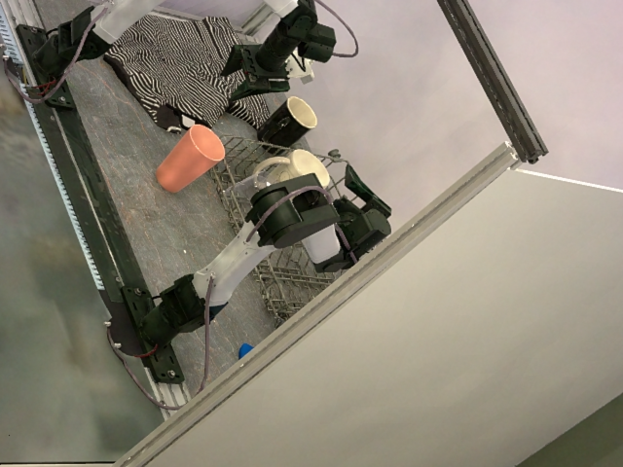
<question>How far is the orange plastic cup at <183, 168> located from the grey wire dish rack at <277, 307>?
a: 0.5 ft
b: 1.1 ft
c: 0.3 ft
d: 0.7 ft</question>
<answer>b</answer>
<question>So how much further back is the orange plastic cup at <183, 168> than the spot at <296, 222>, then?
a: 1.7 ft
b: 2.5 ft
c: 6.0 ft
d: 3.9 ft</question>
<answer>a</answer>
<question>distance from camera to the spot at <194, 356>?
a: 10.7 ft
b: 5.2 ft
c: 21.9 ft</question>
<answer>a</answer>
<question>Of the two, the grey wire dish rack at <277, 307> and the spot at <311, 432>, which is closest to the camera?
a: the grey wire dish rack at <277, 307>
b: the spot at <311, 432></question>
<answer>b</answer>
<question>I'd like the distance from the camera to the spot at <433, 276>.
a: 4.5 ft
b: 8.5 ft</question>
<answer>b</answer>
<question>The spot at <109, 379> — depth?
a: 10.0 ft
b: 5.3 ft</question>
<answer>a</answer>
